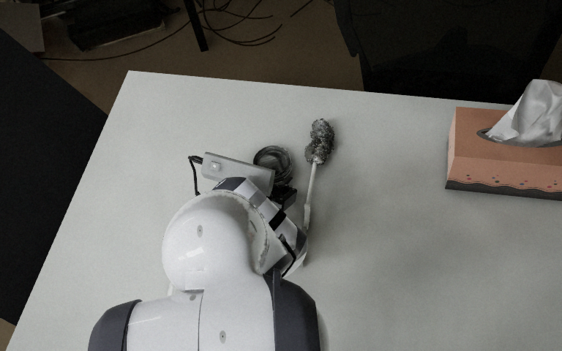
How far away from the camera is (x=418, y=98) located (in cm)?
124.7

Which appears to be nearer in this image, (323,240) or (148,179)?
(323,240)

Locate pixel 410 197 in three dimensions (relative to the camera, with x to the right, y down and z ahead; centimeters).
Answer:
(25.9, 4.5, 112.1)

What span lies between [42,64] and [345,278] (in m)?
0.84

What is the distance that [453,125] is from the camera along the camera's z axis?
1.09 meters

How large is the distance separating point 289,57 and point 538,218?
1.44m

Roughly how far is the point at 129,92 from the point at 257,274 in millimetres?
929

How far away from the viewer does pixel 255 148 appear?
4.006ft

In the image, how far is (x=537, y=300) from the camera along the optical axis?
991 mm

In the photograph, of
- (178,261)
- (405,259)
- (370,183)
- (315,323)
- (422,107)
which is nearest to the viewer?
(315,323)

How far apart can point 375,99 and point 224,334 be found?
0.89 m

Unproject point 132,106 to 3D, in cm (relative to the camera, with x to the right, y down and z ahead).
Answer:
(-35.1, -16.3, 132.0)

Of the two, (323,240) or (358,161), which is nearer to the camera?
(323,240)

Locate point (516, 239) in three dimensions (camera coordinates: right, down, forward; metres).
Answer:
(0.444, 0.120, 1.053)

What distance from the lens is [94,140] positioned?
1357 millimetres

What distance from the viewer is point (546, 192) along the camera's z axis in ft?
3.50

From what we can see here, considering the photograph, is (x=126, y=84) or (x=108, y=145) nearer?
(x=108, y=145)

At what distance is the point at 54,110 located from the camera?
4.268ft

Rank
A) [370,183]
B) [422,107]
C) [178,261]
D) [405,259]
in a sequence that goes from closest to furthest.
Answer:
1. [178,261]
2. [405,259]
3. [370,183]
4. [422,107]

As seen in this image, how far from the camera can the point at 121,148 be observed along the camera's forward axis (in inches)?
49.57

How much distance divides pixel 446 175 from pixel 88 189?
0.75 m

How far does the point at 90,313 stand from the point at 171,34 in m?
1.64

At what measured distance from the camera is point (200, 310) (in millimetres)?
486
